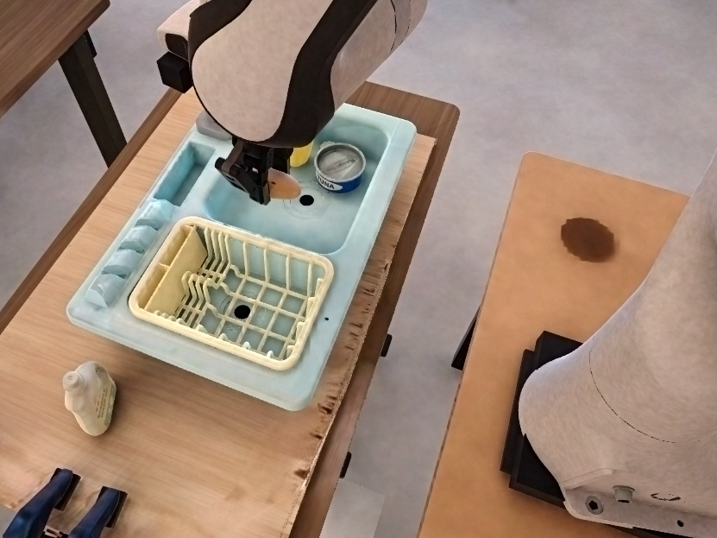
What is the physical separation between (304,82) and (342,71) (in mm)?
36

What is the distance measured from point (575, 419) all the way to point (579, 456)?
36mm

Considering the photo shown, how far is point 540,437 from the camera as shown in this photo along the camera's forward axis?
1.847 feet

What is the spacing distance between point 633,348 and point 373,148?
0.429 meters

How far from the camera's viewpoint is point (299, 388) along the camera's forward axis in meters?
0.527

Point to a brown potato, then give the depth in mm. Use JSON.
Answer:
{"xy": [280, 182], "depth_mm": 608}

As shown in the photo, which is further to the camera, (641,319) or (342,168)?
(342,168)

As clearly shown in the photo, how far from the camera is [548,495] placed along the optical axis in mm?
556

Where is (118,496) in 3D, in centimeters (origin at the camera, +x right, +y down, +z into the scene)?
(-22.7, 21.4, 52.9)

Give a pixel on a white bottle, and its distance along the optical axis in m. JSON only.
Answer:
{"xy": [101, 403], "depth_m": 0.551}

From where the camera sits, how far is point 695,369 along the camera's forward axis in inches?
15.17

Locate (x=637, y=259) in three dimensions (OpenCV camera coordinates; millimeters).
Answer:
(358, -13, 747)

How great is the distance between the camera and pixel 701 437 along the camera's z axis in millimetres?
438

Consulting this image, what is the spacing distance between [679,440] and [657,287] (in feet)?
0.428

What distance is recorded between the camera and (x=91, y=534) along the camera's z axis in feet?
1.600

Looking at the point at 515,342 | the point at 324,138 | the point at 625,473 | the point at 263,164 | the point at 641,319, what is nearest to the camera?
the point at 641,319

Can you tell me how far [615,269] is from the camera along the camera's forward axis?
73.6cm

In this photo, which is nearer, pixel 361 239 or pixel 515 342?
pixel 361 239

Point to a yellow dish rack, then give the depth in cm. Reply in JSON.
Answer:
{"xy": [158, 294], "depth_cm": 56.5}

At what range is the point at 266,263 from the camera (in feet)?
2.005
